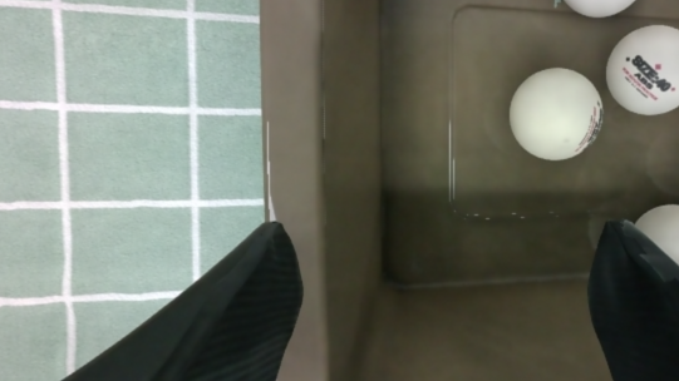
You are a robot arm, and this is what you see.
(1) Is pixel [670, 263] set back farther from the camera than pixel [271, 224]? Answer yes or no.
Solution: no
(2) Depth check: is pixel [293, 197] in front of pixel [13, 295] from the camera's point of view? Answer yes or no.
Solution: yes
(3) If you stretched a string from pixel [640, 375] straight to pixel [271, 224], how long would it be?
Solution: 72 mm
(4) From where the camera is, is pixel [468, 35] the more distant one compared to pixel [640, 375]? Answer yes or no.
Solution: yes
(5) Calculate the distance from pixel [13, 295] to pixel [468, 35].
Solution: 218 mm
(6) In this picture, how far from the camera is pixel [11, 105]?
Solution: 220 mm
